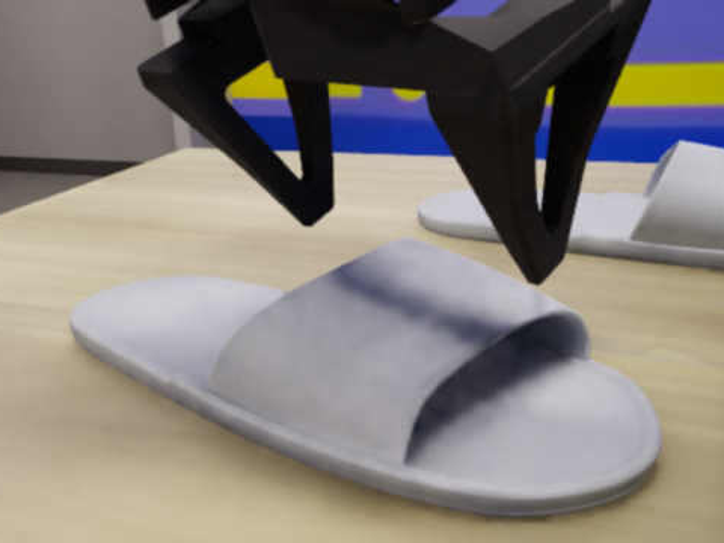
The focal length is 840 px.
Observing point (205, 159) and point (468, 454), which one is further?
point (205, 159)

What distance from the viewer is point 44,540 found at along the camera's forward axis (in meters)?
0.237

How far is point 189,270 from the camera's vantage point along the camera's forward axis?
45.6 centimetres

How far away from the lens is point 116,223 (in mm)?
553

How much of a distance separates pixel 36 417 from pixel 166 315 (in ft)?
0.245

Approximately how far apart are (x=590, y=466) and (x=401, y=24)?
14.0 cm

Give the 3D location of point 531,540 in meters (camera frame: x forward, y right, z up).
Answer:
(0.230, 0.046, -0.073)

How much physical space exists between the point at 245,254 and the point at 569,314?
23.4 centimetres

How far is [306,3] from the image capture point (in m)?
0.191

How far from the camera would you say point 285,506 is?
249 mm

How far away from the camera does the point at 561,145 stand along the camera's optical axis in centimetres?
22.5

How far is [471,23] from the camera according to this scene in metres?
0.174

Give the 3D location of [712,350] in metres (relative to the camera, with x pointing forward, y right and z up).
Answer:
(0.337, 0.138, -0.031)

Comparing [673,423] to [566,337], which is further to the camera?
[566,337]

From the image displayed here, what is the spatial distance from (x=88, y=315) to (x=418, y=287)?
0.160 meters

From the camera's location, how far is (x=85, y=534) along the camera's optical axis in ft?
0.784

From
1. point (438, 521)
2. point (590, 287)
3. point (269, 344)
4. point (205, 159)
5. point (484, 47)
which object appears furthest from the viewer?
point (205, 159)
